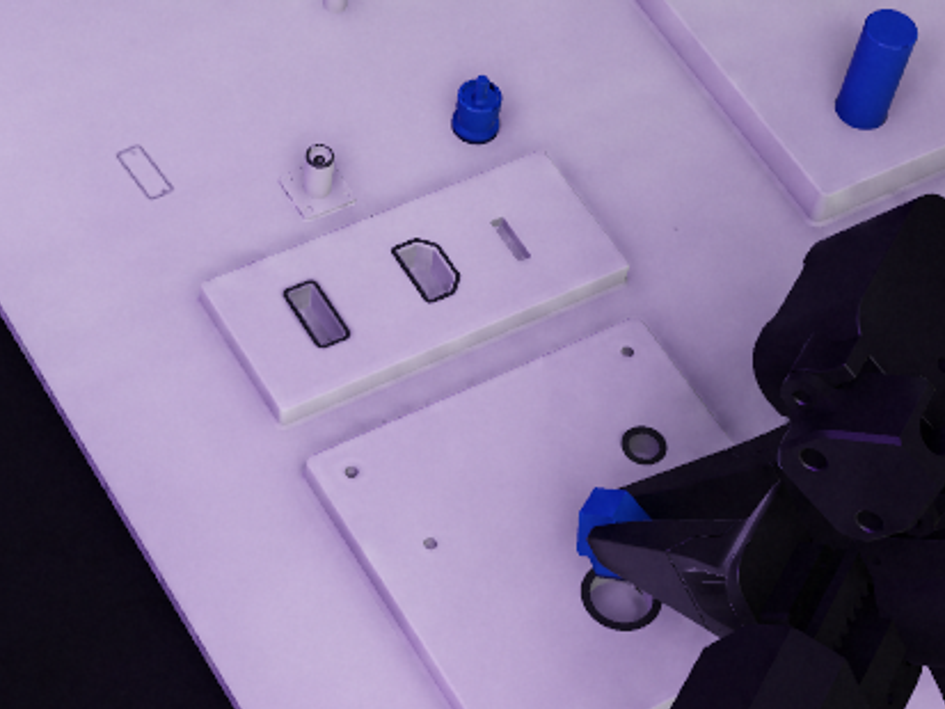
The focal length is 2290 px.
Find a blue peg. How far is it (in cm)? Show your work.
Location: (886, 69)
Edge pixels: (854, 127), (898, 11)
Size in pixels = √((898 − 854)² + (127 − 11)²) = 124 px
Physical size ≈ 3.8 cm
Distance = focal length × physical size / size in pixels = 2290 × 3.8 / 124 = 70.2 cm
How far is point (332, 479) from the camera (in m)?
0.62
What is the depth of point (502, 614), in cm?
60.5
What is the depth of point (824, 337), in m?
0.46
